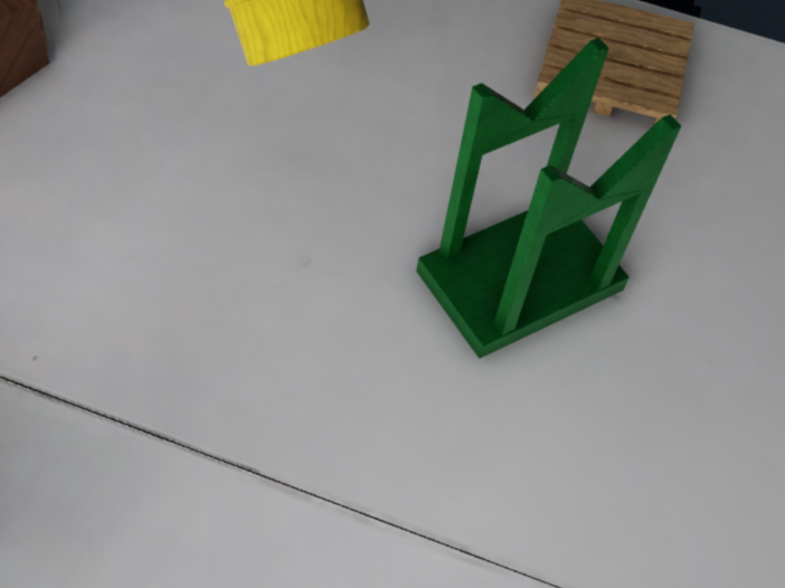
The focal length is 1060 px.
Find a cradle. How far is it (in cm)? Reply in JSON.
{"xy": [514, 280], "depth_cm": 49.5}
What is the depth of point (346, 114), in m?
0.617
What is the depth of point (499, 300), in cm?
54.2
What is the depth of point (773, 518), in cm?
50.4
